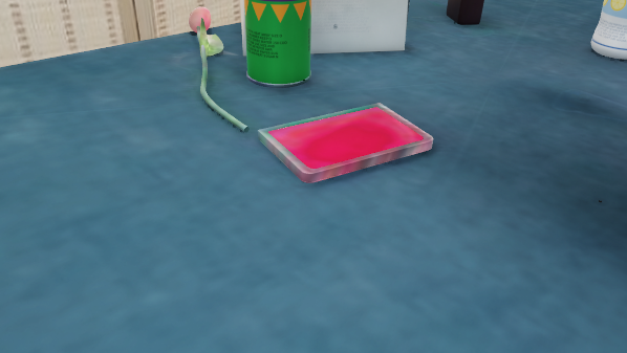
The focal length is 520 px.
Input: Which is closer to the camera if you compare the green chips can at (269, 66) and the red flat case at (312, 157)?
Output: the red flat case
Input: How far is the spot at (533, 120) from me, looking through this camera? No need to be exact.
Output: about 50 centimeters
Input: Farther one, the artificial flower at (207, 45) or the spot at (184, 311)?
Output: the artificial flower at (207, 45)
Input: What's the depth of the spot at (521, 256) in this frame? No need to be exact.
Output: about 33 centimeters
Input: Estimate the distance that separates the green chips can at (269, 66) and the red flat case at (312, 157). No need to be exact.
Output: about 17 centimeters
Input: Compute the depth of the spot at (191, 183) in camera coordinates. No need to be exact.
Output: about 39 centimeters
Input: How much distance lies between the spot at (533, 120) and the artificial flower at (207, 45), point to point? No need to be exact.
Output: about 39 centimeters
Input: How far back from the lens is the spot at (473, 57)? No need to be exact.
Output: about 66 centimeters
